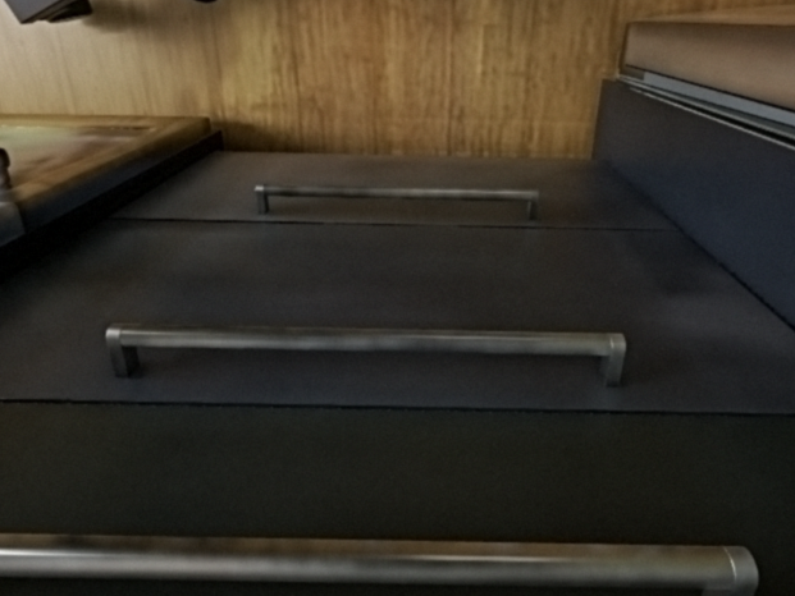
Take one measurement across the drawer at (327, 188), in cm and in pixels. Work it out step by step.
Real span ≈ 66.1 cm
Edges: (158, 185), (640, 195)
Span in the image = √((640 - 158)² + (195 - 185)²) = 482 px
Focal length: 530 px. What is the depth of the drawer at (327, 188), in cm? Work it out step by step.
Depth = focal length · real span / span in the image = 530 · 66.1 / 482 = 72.7 cm
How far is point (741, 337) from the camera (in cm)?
40.7
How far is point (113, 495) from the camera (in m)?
0.264
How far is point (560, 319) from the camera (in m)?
0.425
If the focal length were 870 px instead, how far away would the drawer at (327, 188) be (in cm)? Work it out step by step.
Depth = focal length · real span / span in the image = 870 · 66.1 / 482 = 119.3 cm
